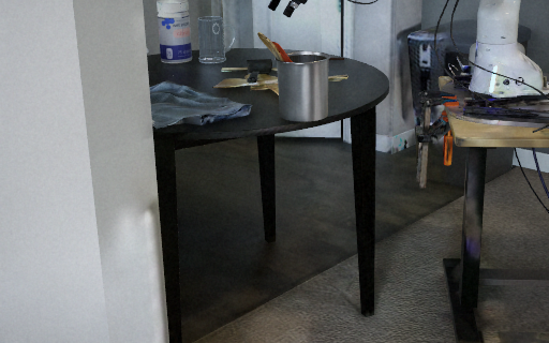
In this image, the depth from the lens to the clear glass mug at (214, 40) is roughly 2.86 m.
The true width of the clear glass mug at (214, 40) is 0.14 m.
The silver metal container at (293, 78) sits 2.15 m from the camera.
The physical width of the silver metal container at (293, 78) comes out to 0.13 m.
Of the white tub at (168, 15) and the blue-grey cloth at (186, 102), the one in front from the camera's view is the blue-grey cloth.
